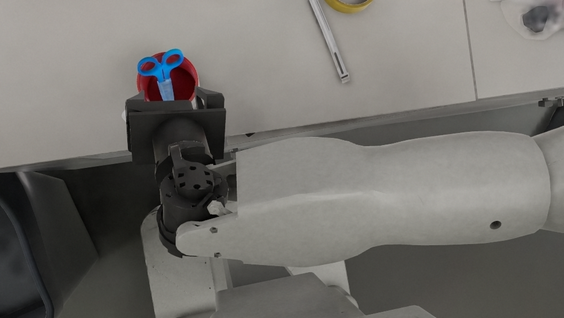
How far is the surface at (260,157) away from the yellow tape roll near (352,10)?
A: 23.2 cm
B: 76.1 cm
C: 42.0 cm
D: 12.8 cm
C
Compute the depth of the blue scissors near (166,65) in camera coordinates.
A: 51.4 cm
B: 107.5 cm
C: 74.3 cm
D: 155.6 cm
C
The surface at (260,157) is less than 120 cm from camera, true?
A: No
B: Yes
B
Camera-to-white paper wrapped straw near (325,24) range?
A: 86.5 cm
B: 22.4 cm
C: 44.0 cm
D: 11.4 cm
A
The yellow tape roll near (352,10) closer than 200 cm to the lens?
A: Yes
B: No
A
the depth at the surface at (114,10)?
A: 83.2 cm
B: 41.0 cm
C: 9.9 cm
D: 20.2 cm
A
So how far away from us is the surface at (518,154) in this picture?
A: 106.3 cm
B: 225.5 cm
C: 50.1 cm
C
